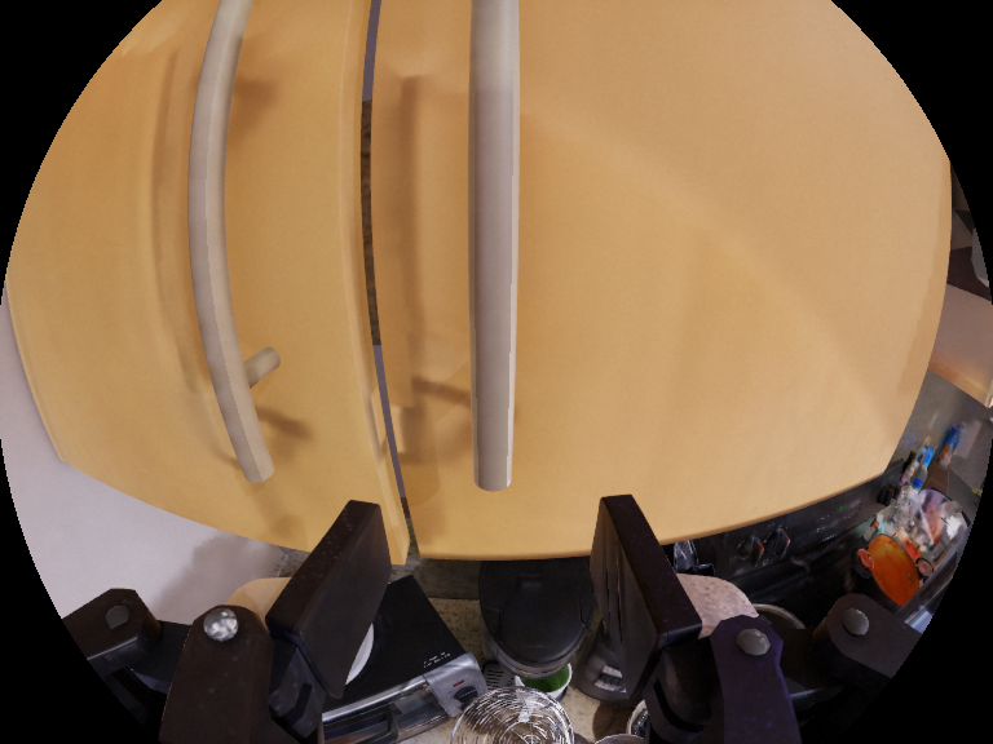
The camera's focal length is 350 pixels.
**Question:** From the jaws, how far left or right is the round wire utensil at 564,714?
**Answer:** Right: 8.0 centimeters.

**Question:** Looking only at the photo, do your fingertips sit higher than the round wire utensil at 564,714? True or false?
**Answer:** True.

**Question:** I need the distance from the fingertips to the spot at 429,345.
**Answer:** Roughly 6.5 centimeters.

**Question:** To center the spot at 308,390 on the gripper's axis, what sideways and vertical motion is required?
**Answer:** Left: 6.7 centimeters; up: 2.2 centimeters.

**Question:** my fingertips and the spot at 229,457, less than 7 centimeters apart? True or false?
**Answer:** False.

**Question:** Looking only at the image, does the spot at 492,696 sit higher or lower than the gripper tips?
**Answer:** Lower.

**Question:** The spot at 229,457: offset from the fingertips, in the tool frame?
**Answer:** Left: 12.6 centimeters; down: 1.4 centimeters; forward: 5.2 centimeters.

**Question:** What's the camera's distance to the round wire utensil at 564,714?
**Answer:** Roughly 25.5 centimeters.

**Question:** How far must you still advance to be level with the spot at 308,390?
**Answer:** Roughly 4.4 centimeters.

